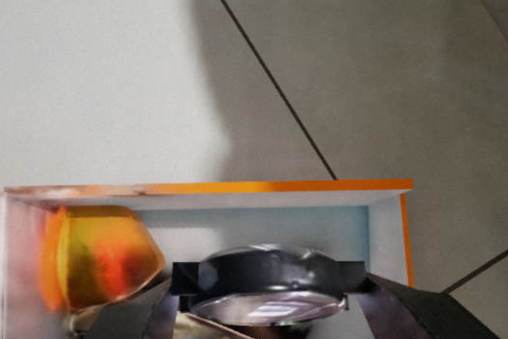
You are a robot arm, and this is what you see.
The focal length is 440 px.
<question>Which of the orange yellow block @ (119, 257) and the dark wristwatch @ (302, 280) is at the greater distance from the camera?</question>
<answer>the orange yellow block</answer>
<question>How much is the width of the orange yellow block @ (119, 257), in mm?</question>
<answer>about 52 millimeters</answer>
